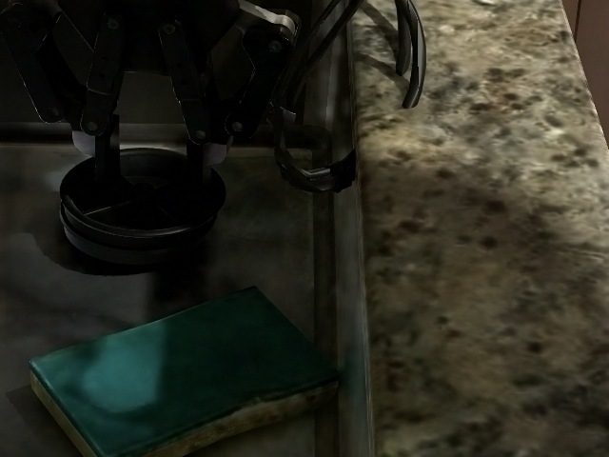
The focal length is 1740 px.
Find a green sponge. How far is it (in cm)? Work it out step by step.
Pixel: (211, 349)
Endpoints: (58, 423), (310, 340)
Apparent span = sqrt((310 - 58)^2 + (423 - 340)^2) = 265 px
True span ≈ 11.7 cm
Depth = focal length * true span / apparent span = 1740 * 11.7 / 265 = 76.8 cm
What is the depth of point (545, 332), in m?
0.540
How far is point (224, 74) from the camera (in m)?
0.915
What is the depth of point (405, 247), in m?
0.578
